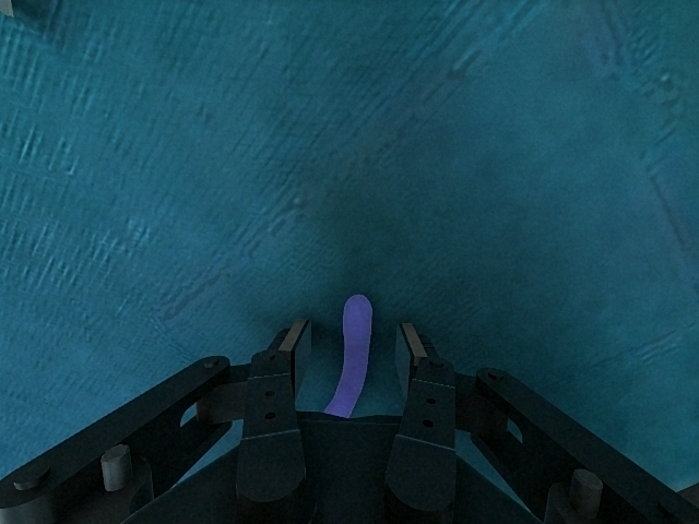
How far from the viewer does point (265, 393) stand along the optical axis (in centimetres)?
8.1

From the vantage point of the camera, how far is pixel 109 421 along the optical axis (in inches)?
2.99

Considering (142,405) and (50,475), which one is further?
(142,405)

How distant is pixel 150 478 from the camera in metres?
0.070

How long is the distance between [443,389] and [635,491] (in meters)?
0.040

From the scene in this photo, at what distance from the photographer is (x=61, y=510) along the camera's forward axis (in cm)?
6.0

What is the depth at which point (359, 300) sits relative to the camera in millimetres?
137

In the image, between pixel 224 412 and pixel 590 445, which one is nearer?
pixel 590 445

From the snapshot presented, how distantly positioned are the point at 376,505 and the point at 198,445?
65 mm

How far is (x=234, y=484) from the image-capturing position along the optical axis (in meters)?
0.061

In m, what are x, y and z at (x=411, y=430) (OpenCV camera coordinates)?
(0.014, 0.038, 0.069)

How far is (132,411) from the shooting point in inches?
3.15

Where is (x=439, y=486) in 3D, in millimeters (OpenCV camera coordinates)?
(15, 39, 52)

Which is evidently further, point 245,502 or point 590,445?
point 590,445

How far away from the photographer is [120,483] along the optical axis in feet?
0.218

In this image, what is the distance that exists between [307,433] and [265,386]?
0.056ft

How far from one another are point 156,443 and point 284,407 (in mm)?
36
